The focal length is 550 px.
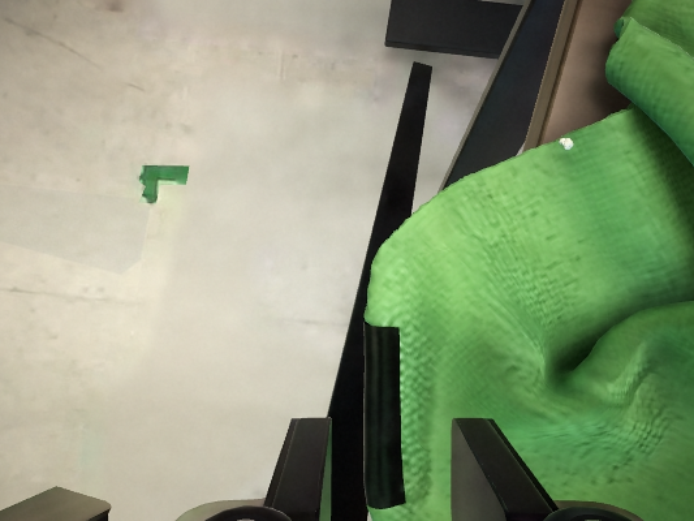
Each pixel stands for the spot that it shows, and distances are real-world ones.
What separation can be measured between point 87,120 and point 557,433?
88.5 cm

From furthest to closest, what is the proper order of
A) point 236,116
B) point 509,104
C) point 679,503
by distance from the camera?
1. point 236,116
2. point 509,104
3. point 679,503

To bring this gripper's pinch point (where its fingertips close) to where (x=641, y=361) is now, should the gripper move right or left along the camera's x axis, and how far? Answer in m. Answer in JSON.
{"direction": "right", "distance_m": 0.067}

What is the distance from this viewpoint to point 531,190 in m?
0.149

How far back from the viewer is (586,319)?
0.491 ft

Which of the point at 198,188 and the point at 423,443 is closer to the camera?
the point at 423,443

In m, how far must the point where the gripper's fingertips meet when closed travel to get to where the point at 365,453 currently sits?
0.047

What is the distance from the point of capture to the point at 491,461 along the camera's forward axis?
8.0 centimetres

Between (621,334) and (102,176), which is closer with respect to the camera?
(621,334)

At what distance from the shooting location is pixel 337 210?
0.857 meters

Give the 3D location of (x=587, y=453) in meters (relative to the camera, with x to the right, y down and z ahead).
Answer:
(0.063, 0.051, 0.144)

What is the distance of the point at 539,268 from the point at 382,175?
2.357 feet

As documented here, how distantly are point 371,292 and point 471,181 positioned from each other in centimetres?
4.0

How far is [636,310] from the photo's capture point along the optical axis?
0.148 meters

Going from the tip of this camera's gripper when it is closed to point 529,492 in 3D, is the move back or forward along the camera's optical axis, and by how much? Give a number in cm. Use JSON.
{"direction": "back", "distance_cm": 3.2}

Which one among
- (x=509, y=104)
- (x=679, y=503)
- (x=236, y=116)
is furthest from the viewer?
(x=236, y=116)

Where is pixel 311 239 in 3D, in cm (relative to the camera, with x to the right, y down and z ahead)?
(-5.4, -3.3, 85.9)

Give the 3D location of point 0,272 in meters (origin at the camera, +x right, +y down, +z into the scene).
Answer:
(-0.538, 0.019, 0.865)

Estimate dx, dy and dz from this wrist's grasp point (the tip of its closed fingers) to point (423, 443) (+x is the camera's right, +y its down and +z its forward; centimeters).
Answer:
(1.2, 1.0, 4.4)

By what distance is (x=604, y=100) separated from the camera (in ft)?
0.494

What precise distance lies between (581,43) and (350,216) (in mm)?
710

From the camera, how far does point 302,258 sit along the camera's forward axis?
0.861 metres

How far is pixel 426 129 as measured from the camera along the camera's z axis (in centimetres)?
85.1

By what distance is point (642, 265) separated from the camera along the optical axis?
0.143m

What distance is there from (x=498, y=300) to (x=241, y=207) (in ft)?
2.468

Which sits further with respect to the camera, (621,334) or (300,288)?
(300,288)

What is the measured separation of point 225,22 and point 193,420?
2.023 feet
